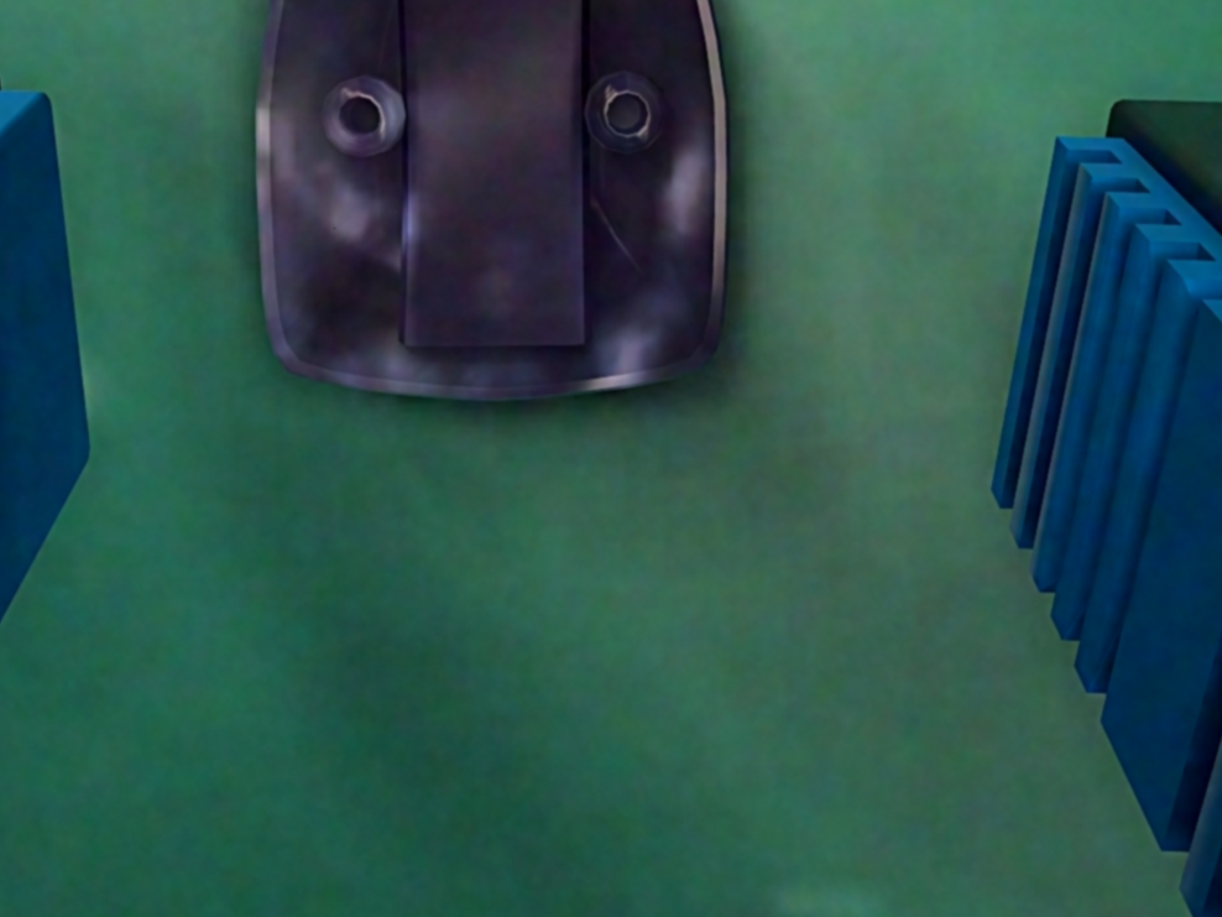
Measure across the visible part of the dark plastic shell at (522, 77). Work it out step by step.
Real size: about 3.4 cm
Endpoints: (258, 77), (725, 77)
Size in the image = 725 - 258 = 467 px
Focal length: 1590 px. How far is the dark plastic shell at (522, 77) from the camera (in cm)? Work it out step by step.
Distance = focal length * real size / size in the image = 1590 * 3.4 / 467 = 11.6 cm
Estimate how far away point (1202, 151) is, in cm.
7.2
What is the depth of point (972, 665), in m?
0.137
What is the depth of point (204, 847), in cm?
14.4
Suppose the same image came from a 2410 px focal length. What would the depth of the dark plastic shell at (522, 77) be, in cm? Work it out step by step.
Distance = focal length * real size / size in the image = 2410 * 3.4 / 467 = 17.5 cm
